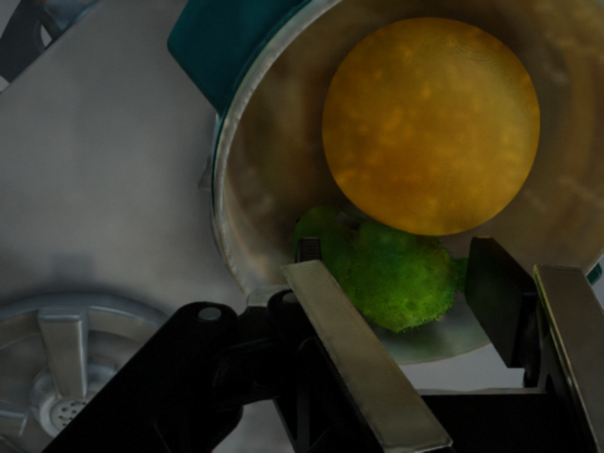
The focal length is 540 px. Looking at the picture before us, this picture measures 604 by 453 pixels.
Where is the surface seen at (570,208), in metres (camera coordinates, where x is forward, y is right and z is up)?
(0.180, 0.090, 0.006)

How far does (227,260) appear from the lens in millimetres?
146

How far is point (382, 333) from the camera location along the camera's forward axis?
0.186 meters

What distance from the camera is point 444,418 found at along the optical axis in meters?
0.086

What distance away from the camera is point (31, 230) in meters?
0.226

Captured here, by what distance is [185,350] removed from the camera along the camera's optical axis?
3.98 inches

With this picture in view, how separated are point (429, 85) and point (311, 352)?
78 mm

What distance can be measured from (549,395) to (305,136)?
127mm

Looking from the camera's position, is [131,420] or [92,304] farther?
[92,304]

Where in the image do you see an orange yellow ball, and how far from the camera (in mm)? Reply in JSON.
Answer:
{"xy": [472, 139], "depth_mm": 136}

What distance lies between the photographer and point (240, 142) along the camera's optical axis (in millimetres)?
190

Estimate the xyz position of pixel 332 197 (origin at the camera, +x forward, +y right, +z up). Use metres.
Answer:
(0.208, 0.012, 0.011)

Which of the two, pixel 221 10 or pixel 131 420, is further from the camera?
pixel 221 10

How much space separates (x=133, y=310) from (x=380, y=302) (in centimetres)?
12.6

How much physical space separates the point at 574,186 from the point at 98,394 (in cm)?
15.9

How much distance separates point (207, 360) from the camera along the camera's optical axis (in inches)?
4.13

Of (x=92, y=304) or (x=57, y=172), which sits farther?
(x=92, y=304)

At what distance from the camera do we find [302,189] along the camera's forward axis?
0.672 feet
